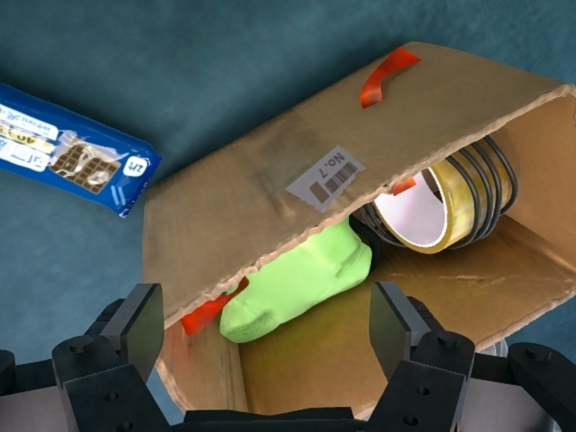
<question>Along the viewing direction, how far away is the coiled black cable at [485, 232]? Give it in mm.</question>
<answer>297 mm</answer>
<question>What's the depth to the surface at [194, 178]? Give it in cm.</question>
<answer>31.6 cm</answer>
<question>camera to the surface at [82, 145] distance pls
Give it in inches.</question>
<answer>11.3 in</answer>
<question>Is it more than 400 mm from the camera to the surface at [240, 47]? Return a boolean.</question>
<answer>False</answer>
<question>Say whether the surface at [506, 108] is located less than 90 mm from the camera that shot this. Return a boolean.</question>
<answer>False</answer>
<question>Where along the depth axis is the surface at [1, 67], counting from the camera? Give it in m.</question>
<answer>0.284 m</answer>
